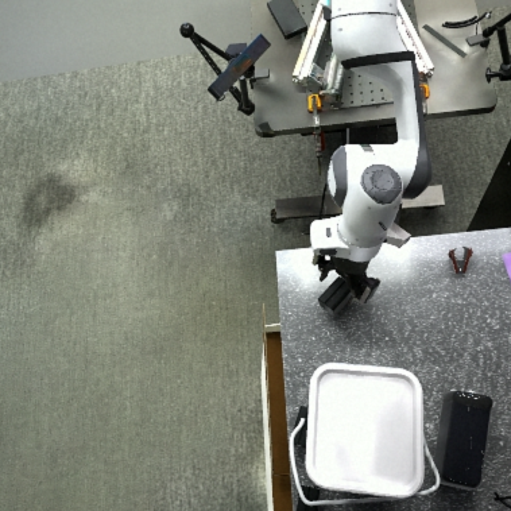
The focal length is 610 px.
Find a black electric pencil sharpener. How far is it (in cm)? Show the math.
Location: (451, 446)
Opposite edges: (455, 486), (469, 391)
Size in pixels = √((469 − 455)² + (486 − 391)²) = 96 px
Actual size ≈ 16.9 cm
Distance from the camera = focal length × actual size / size in pixels = 610 × 16.9 / 96 = 107.4 cm
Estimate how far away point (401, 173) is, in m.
1.058
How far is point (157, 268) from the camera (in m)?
2.365
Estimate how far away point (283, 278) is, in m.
1.355
